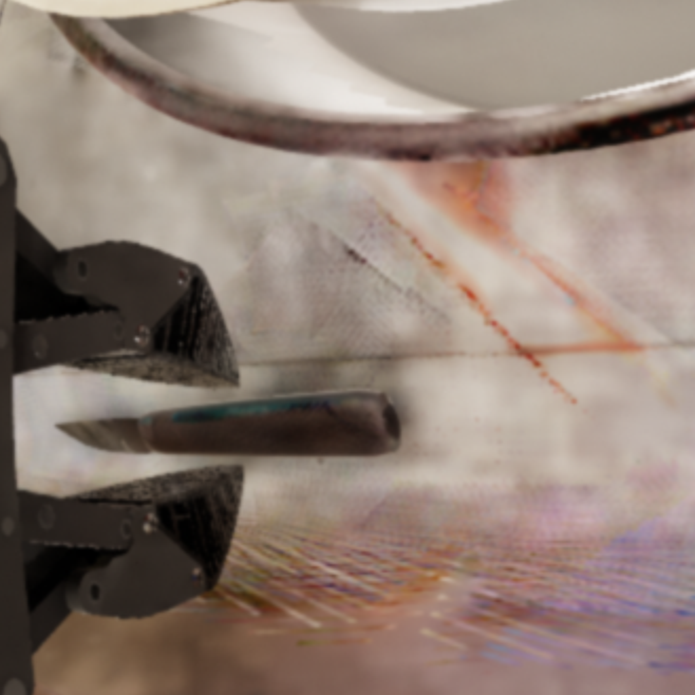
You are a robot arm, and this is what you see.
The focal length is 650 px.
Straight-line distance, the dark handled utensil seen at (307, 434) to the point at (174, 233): 3.4 in.
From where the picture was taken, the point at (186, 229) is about 8.7 in away.
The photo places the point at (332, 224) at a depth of 7.6 in.
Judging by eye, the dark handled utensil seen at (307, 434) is 7.8 in from the camera.
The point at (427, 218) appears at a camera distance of 7.0 in.
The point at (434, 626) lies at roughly 5.7 in from the camera.
